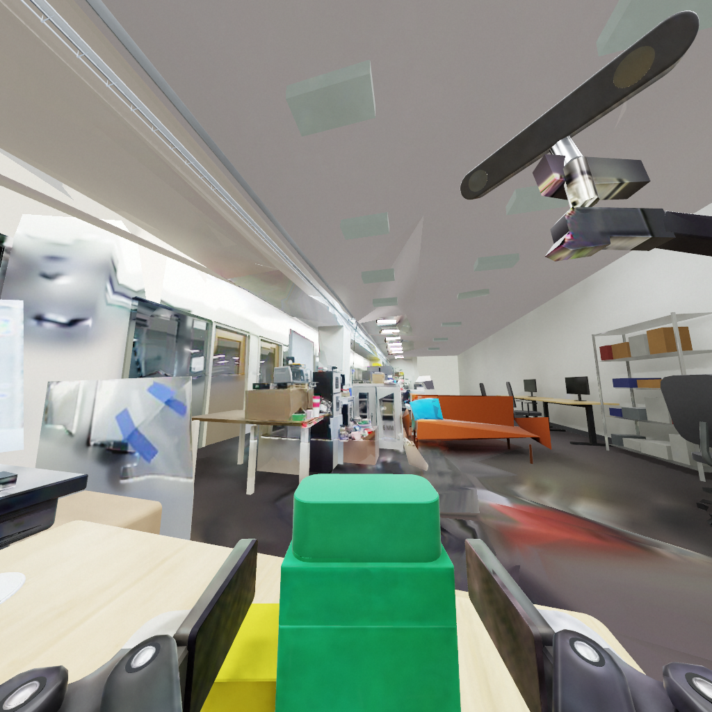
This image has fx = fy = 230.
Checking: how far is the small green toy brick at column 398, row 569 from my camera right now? about 0.081 m
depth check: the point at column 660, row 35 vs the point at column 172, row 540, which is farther the point at column 172, row 540
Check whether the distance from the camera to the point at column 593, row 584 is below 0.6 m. no
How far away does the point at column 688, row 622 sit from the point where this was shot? about 0.979 m
